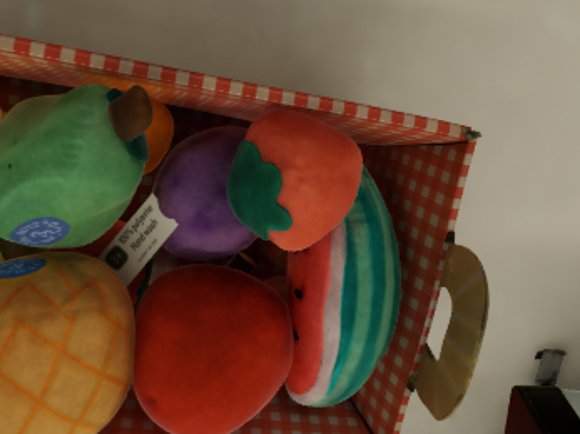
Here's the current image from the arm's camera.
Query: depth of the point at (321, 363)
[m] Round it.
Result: Depth: 0.26 m.
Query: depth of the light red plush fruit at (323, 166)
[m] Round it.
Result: Depth: 0.21 m.
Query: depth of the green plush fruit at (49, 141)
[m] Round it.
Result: Depth: 0.20 m.
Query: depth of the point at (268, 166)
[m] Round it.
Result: Depth: 0.22 m.
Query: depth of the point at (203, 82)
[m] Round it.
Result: Depth: 0.22 m.
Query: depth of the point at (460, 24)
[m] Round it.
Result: Depth: 0.33 m.
